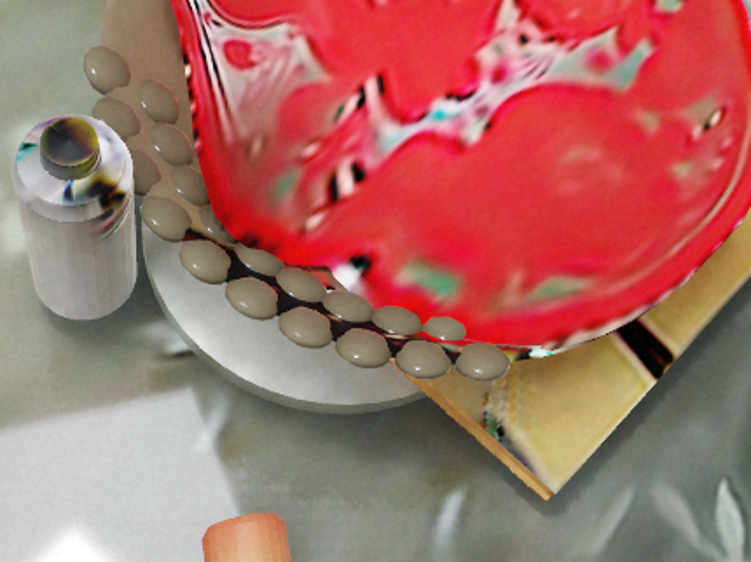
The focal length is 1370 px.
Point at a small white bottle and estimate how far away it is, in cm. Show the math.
Pixel: (84, 266)
Opposite edges: (21, 220), (134, 212)
Apparent span = sqrt((134 - 21)^2 + (220 - 212)^2) = 113 px
Physical span ≈ 4.6 cm
Distance from the camera = focal length * physical span / apparent span = 1370 * 4.6 / 113 = 55.8 cm
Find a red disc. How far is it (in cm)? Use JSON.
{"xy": [570, 9], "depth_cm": 71.0}
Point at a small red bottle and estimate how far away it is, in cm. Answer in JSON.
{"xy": [252, 561], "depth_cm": 60.5}
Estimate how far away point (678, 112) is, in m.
0.697
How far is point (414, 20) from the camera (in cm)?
68.3
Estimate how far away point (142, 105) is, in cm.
62.9
